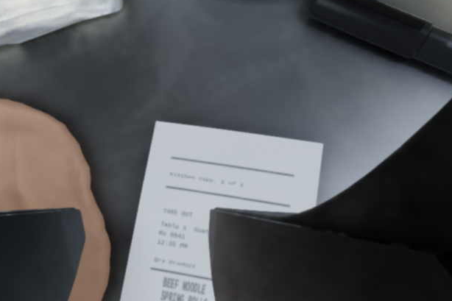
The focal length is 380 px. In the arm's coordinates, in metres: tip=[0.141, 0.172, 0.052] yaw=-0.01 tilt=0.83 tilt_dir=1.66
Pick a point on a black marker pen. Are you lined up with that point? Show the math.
Black marker pen: pixel (442, 44)
Where the gripper would land, going straight down: (176, 226)
Offset right in the image ≈ 0.119 m
Offset up in the image ≈ 0.079 m
Image right, in the arm's axes = (cos(yaw), sin(yaw)) = (cos(-0.01), sin(-0.01)) = (1.000, -0.010)
Image up, in the arm's axes = (-sin(yaw), cos(yaw)) = (0.010, 1.000)
Move = offset right × image right + offset up × image up = 0.119 × (1.000, -0.010) + 0.079 × (0.010, 1.000) = (0.120, 0.078) m
New position = tip + move = (0.141, 0.172) + (0.120, 0.078) = (0.261, 0.250) m
Length of the move = √(0.120² + 0.078²) = 0.143 m
Lined up (within 0.02 m)? 0.143 ≥ 0.02, so no
